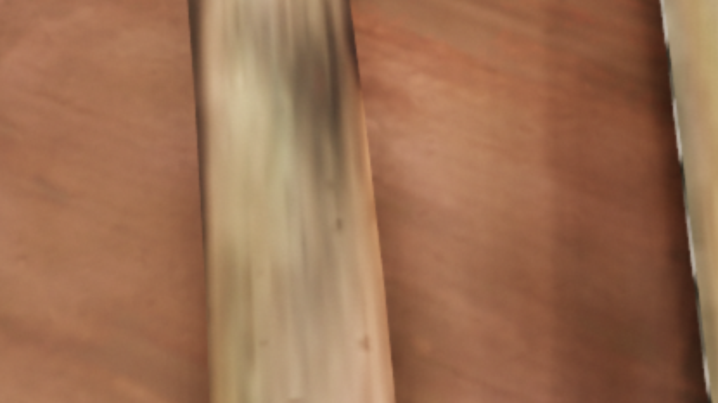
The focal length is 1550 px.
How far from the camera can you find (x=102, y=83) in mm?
210

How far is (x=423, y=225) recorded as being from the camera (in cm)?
19.9

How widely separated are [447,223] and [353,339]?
0.05m

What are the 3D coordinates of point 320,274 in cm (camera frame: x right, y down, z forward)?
(-0.4, 0.7, 15.9)

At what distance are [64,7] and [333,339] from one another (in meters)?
0.08

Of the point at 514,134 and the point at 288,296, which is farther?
the point at 514,134

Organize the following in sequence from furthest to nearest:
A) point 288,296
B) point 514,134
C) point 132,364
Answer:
point 514,134 > point 132,364 > point 288,296

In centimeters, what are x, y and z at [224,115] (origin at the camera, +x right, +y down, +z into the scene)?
(-1.5, -0.9, 16.8)

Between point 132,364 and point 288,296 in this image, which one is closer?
point 288,296

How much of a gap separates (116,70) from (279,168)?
0.182 feet

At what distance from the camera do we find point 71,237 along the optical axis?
19.6 centimetres

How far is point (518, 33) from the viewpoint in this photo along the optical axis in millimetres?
217

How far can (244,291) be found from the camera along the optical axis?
0.519 ft

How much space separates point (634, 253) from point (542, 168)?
0.055ft

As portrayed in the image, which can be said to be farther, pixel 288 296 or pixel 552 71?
pixel 552 71

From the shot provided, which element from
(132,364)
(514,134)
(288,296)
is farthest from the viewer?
(514,134)

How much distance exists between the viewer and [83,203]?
19.9 centimetres

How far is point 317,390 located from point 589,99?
7.6 centimetres

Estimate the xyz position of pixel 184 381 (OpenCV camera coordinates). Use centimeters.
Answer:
(-2.1, 2.2, 18.6)

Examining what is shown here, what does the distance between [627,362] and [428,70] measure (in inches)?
1.97

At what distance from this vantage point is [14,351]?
0.614 ft

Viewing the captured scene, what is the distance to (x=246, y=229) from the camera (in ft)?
0.53

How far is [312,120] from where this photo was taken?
0.17 metres
